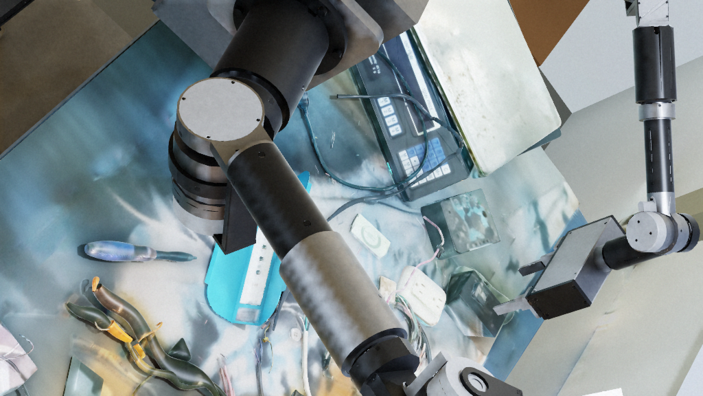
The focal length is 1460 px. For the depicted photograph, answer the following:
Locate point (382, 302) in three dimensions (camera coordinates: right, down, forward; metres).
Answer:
(0.026, 0.090, 1.264)

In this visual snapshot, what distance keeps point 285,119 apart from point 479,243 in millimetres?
735

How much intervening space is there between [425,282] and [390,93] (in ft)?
0.908

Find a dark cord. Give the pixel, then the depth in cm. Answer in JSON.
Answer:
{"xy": [302, 105], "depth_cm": 205.2}

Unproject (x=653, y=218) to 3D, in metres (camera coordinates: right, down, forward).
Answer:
(0.378, 0.025, 1.823)

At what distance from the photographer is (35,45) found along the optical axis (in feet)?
7.328

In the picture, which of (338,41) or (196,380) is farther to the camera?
(196,380)

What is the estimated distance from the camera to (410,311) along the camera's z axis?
206.7 cm

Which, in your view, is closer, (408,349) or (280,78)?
(408,349)

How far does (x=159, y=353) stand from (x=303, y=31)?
47.3 cm

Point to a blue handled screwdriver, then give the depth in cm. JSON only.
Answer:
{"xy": [113, 248], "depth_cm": 175.1}

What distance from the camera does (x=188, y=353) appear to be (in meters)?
1.795

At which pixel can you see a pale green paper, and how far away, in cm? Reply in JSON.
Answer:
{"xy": [379, 242], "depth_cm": 208.2}

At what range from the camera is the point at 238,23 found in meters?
1.589

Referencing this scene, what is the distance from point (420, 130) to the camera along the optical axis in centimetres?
213.2

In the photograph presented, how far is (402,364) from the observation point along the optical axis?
4.075 feet

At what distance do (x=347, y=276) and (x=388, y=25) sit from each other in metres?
0.407

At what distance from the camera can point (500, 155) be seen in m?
2.151

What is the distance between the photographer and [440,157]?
2.132 m

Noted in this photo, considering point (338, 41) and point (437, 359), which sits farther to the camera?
point (338, 41)
